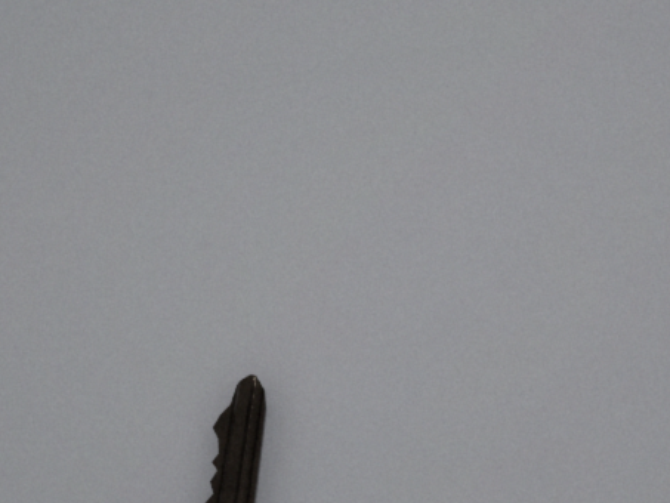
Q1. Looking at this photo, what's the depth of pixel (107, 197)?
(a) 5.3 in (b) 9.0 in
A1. (a) 5.3 in

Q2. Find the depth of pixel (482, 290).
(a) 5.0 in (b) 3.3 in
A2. (a) 5.0 in

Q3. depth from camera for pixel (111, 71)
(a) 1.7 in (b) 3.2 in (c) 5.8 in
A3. (c) 5.8 in

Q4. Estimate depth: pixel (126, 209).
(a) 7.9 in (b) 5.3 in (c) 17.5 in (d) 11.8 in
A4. (b) 5.3 in

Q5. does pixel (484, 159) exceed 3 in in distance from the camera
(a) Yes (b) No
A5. (a) Yes

